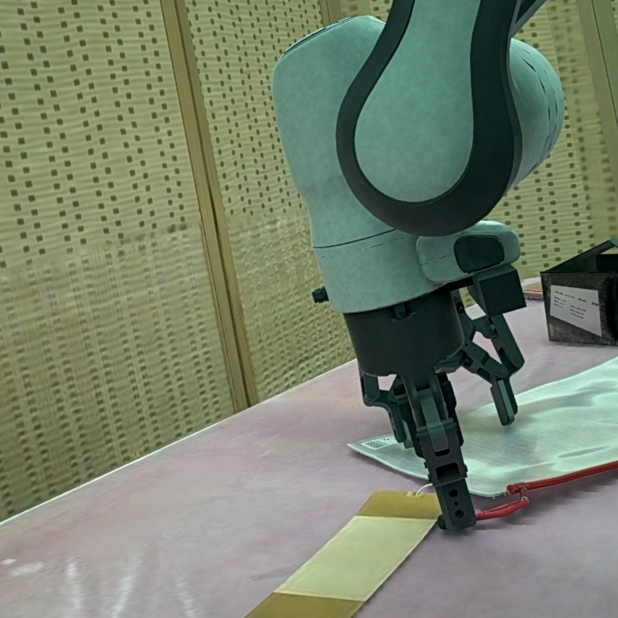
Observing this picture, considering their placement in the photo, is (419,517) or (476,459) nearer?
(419,517)

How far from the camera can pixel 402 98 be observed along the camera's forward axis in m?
0.520

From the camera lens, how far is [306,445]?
980mm

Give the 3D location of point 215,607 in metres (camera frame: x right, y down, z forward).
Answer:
(-0.062, 0.197, 0.664)

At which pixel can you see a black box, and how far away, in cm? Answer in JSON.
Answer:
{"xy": [584, 310], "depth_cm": 117.7}

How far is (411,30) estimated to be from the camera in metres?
0.520

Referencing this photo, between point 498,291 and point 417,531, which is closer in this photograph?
point 498,291

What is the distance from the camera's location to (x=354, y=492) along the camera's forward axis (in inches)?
32.77

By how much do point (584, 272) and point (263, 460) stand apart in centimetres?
45.7

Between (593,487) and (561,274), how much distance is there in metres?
0.473

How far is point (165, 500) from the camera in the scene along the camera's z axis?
0.887 metres

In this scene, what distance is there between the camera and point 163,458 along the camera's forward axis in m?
1.012

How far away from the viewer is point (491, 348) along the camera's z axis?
124.6 centimetres

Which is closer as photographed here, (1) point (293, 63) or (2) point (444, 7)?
(2) point (444, 7)

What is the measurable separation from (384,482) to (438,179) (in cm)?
38.6

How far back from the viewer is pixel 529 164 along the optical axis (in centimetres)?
58.6

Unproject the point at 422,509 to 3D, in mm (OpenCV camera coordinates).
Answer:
(86, 151, 764)

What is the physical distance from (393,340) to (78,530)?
35.1cm
